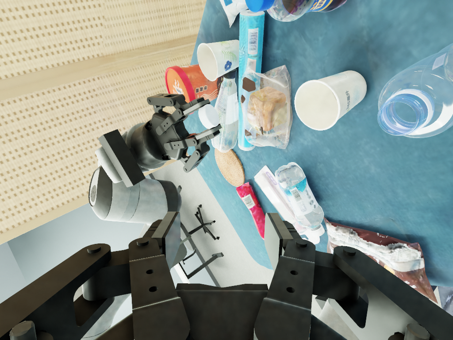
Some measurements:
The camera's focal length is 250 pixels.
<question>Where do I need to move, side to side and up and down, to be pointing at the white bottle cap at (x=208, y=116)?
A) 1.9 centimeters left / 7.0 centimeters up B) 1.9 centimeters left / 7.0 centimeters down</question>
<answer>A)</answer>
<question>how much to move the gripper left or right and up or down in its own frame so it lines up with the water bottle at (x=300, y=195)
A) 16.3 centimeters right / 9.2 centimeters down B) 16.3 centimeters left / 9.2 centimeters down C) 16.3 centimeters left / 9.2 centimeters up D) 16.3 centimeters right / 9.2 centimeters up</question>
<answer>A)</answer>
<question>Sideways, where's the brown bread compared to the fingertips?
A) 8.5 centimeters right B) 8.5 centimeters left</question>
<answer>A)</answer>
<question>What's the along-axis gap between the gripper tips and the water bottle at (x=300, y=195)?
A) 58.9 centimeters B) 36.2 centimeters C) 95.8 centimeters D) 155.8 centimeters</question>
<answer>B)</answer>
